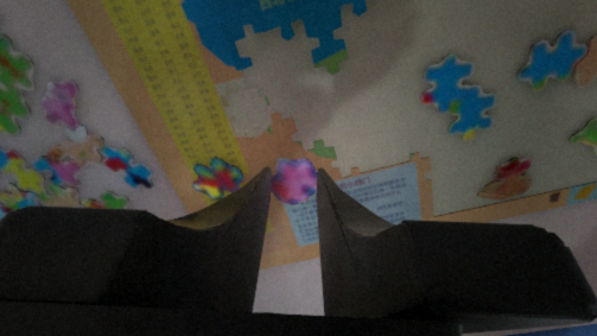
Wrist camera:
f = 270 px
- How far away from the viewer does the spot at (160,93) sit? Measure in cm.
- 16.4 cm
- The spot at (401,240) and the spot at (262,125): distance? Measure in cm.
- 14.9 cm
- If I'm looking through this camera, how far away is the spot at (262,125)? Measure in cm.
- 17.3 cm
